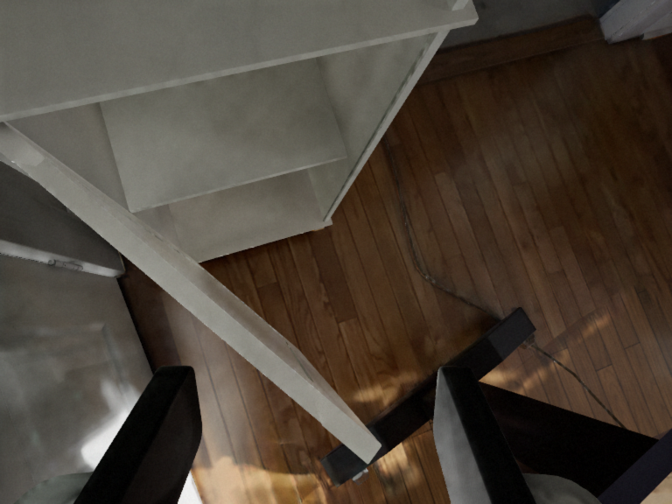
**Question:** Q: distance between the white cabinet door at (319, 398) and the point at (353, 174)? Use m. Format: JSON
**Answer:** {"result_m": 0.471}

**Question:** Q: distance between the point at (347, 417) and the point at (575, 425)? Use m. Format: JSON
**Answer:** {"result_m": 0.467}

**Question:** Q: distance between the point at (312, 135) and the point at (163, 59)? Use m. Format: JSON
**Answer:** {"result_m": 0.410}

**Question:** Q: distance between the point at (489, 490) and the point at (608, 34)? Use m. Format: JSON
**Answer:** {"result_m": 1.750}

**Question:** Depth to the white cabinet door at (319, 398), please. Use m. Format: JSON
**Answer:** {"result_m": 0.275}

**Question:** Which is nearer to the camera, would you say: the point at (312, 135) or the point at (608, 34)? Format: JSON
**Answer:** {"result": "point at (312, 135)"}

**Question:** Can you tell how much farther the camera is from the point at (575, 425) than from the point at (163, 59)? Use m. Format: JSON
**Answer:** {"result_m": 0.305}

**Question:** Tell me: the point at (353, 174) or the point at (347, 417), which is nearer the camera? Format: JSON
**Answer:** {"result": "point at (347, 417)"}

